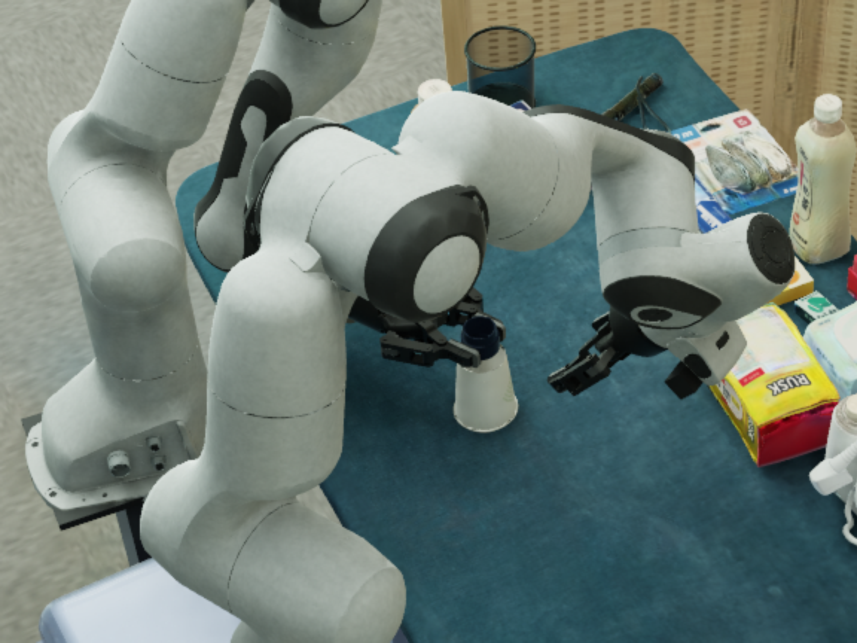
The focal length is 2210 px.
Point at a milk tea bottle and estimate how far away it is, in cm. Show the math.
Position in the image: (823, 168)
Endpoints: (797, 190), (849, 193)
Span in pixels = √((849 − 797)² + (193 − 190)²) = 52 px
Real span ≈ 6.1 cm
Depth = focal length × real span / span in pixels = 2210 × 6.1 / 52 = 259.2 cm
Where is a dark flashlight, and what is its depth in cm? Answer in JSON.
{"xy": [649, 85], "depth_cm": 283.9}
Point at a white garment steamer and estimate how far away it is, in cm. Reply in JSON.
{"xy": [835, 472], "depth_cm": 229.0}
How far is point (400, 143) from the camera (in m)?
1.773
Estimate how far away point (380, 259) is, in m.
1.677
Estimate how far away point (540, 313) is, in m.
2.571
